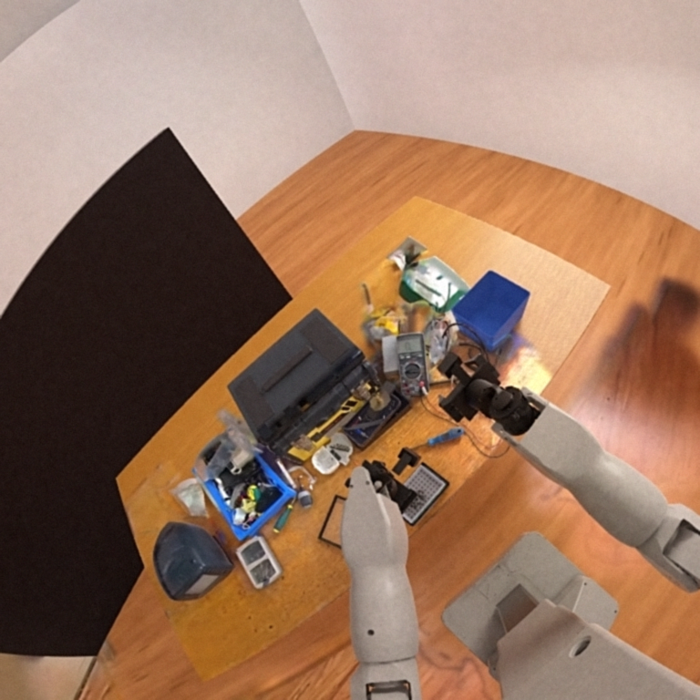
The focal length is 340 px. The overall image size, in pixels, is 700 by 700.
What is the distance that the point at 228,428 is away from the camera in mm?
1043

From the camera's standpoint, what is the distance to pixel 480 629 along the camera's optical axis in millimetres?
903

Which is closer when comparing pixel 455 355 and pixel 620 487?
pixel 620 487

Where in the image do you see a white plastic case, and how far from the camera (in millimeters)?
(329,467), 953 millimeters

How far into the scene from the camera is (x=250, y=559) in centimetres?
84.2

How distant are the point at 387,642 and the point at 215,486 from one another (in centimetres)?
81.7

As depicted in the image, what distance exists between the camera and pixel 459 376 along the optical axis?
61.0 centimetres

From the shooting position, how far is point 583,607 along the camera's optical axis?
0.703 metres

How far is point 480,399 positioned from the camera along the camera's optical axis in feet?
1.868

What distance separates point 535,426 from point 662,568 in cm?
33.7

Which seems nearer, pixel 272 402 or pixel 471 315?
pixel 272 402

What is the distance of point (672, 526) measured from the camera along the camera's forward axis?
0.977 ft

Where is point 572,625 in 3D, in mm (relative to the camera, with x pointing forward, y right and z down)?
(349, 369, 457)

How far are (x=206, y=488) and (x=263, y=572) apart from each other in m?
0.321

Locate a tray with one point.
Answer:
(364, 440)

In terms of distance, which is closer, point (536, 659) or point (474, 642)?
point (536, 659)

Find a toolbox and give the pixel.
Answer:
(320, 380)

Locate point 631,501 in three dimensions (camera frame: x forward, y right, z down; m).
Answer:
(0.343, 0.406, 0.219)

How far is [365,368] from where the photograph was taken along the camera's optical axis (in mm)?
890

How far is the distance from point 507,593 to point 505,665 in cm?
68.7
